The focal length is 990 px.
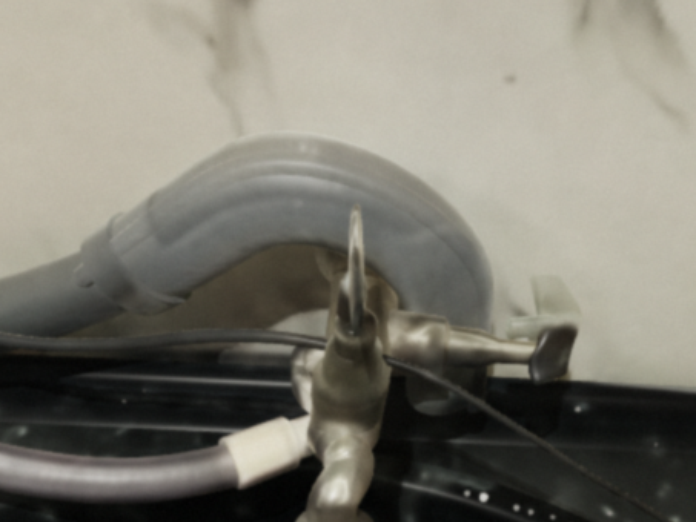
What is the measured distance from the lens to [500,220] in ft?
1.262

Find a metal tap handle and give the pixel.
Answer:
[355,304]

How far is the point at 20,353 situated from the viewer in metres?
0.439

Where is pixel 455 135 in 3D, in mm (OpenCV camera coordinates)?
(40, -46, 365)

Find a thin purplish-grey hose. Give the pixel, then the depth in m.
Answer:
(240, 461), 0.357 m

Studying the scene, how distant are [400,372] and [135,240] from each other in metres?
0.103

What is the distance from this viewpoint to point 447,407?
384 mm

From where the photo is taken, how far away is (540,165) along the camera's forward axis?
370 millimetres

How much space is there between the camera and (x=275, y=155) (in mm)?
334

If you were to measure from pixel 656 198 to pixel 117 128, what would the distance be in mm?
204

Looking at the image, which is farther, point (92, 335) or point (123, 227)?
point (92, 335)

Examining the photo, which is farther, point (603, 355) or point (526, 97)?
point (603, 355)

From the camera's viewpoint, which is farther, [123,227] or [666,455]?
[666,455]

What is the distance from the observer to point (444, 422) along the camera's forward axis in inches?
16.84

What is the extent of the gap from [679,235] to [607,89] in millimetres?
71

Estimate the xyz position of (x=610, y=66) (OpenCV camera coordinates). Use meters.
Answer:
(0.092, -0.068, 0.346)

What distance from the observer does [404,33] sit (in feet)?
1.128

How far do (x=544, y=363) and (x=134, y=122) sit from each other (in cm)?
17.3

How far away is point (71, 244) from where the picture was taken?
1.324ft
